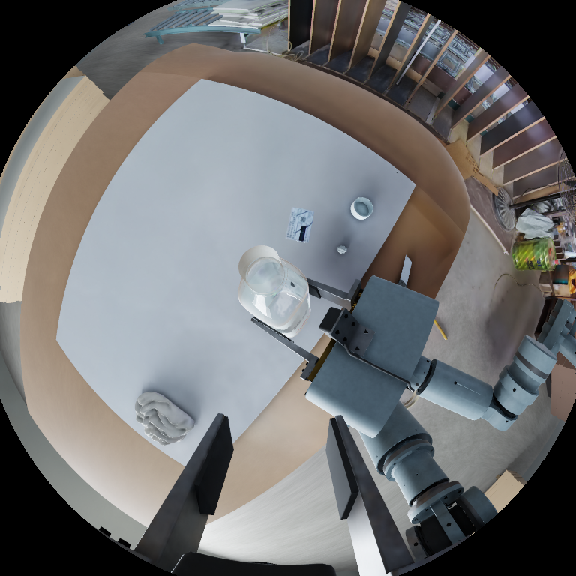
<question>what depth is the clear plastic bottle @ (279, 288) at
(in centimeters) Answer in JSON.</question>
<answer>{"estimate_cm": 17.2}</answer>
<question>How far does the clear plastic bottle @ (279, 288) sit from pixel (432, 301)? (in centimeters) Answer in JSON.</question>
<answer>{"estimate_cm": 15.8}</answer>
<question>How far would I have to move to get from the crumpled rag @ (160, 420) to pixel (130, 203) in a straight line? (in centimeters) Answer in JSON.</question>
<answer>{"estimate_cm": 48.4}</answer>
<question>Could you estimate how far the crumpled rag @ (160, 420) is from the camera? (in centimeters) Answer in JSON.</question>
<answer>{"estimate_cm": 34.1}</answer>
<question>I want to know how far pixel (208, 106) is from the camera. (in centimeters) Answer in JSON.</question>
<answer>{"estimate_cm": 34.8}</answer>
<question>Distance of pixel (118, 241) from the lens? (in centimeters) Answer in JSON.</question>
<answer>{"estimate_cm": 36.2}</answer>
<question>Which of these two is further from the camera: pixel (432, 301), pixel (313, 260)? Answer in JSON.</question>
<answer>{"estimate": "pixel (313, 260)"}</answer>
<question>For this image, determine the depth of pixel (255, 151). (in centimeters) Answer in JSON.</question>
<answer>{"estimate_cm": 35.5}</answer>
